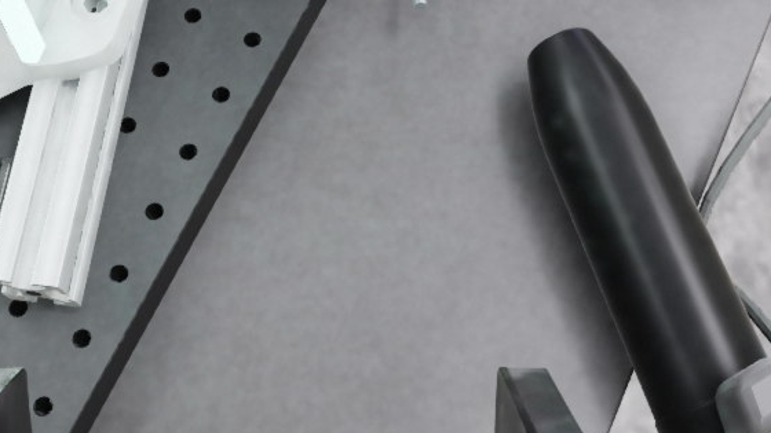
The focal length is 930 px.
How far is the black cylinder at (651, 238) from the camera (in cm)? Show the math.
Physical size ≈ 3.8 cm
Edges: (590, 263), (701, 218)
Size in the image = √((701 - 590)² + (263 - 218)²) = 120 px
Depth = focal length × physical size / size in the image = 930 × 3.8 / 120 = 29.4 cm
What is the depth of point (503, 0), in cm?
37.0
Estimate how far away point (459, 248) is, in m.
0.338
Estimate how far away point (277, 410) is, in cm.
32.1
